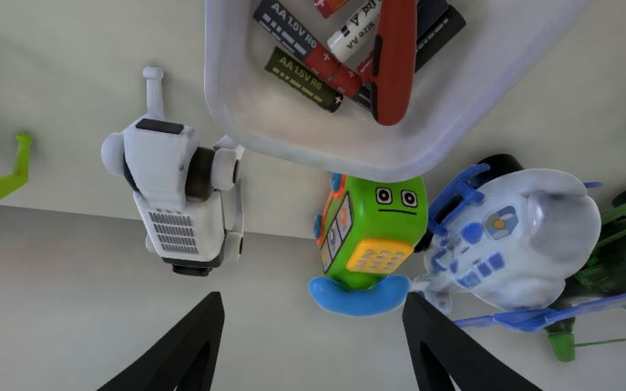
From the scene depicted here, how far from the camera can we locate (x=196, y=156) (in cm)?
13.0

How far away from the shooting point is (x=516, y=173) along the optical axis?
176mm

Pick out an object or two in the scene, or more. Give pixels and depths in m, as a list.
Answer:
- olive battery (280, 62): 0.138 m
- white battery (362, 25): 0.127 m
- white toy robot dog (162, 162): 0.116 m
- slate battery (308, 54): 0.135 m

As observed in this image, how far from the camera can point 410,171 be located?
14.6cm

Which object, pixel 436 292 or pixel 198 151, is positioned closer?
pixel 198 151

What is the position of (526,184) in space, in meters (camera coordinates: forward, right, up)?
(0.167, 0.135, 0.007)

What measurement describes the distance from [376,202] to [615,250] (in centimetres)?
23.5

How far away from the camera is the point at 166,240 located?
0.519ft

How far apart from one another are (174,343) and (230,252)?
0.426 ft

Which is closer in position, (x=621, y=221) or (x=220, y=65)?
(x=220, y=65)

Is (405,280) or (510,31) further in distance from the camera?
(405,280)

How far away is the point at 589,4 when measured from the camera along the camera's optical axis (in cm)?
8.9

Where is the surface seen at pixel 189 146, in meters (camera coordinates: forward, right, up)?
(0.121, -0.059, 0.023)

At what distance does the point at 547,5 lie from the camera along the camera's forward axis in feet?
0.330

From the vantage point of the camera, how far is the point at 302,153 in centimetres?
13.5

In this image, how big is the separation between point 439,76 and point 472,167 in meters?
0.068

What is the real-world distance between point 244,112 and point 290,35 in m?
0.045

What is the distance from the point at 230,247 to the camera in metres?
0.191
